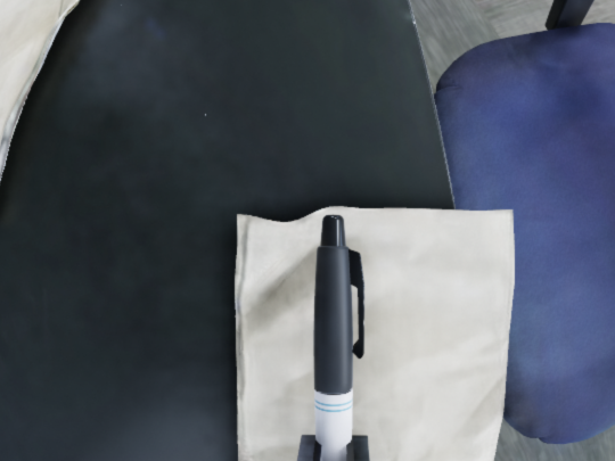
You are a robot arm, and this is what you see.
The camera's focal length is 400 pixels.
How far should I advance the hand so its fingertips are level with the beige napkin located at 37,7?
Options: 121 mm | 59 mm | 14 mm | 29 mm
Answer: 59 mm
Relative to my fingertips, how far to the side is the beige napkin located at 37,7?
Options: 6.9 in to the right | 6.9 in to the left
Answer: 6.9 in to the left
